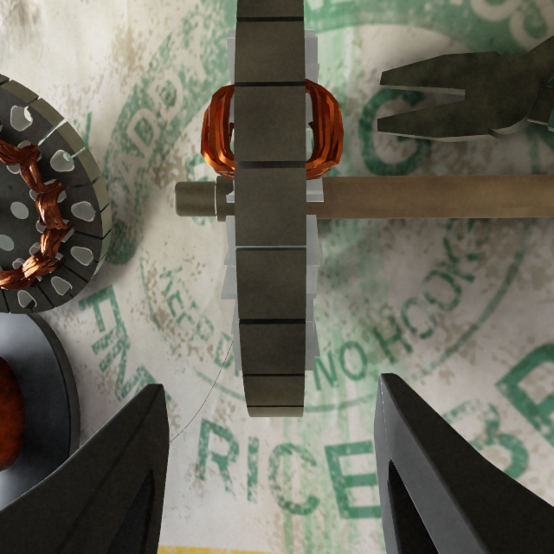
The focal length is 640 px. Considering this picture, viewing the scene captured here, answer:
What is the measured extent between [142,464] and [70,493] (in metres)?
0.021

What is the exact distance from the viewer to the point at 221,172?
148 millimetres

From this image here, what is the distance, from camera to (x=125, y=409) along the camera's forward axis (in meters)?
0.100

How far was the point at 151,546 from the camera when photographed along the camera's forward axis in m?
0.102

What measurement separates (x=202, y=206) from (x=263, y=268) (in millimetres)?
60

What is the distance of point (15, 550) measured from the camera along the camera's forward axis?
64 mm

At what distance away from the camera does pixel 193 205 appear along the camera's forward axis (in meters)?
0.181

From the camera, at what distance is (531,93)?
0.611 feet

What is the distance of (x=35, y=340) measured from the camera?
1.099 feet

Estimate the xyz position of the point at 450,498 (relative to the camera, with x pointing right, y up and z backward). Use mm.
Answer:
(19, -24, -69)

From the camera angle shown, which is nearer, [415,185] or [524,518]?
[524,518]

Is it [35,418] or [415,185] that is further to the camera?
[35,418]

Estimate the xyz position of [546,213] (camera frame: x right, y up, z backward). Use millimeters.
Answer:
(77, 18, -181)

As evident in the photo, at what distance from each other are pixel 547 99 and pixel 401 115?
4.6cm

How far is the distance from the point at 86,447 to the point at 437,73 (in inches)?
6.49

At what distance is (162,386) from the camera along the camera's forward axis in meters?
0.111

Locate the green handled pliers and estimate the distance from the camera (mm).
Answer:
(519,102), 188 mm

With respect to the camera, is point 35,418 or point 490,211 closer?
point 490,211

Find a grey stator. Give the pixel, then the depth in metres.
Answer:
(273,229), 0.125 metres
